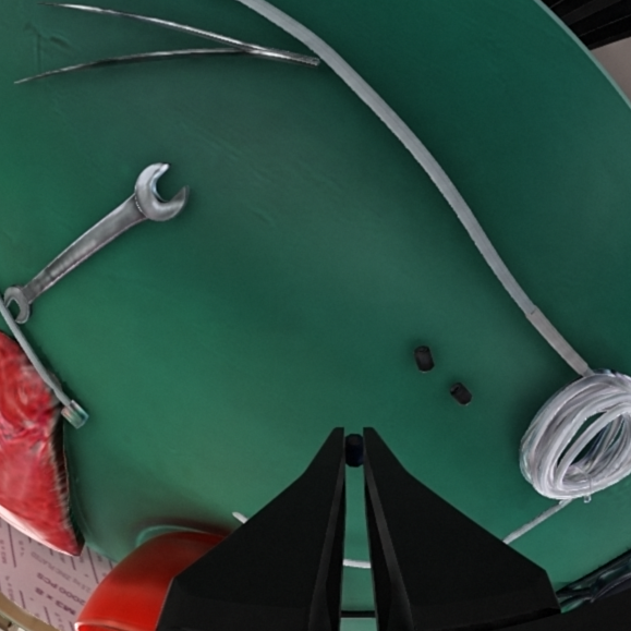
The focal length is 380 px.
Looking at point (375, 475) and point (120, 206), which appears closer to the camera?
point (375, 475)

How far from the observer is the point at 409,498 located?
0.204 feet

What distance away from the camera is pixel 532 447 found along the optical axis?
143 millimetres

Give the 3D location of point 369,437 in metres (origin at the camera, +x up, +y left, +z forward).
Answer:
(-0.033, -0.014, 0.098)

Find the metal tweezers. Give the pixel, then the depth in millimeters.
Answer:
[251, 52], 105 millimeters

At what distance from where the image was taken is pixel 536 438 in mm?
141

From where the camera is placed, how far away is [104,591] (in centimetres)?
14.7

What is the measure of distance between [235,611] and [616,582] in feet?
1.29

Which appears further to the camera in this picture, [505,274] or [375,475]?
[505,274]

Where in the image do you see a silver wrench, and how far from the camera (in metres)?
[113,226], 0.136 metres

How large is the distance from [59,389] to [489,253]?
0.695 feet

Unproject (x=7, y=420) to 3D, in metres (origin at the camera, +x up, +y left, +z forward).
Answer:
(-0.055, 0.164, 0.151)

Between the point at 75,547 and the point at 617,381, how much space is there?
35.0cm

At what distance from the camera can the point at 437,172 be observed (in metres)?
0.12

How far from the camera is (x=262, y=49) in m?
0.10

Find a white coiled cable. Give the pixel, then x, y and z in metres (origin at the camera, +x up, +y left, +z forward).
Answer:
(558,433), at (-0.051, -0.102, 0.134)

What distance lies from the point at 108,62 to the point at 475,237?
153 mm

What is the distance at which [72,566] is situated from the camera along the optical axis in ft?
0.72

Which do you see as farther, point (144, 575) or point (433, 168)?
point (144, 575)

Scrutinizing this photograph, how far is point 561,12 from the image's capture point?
0.31 metres
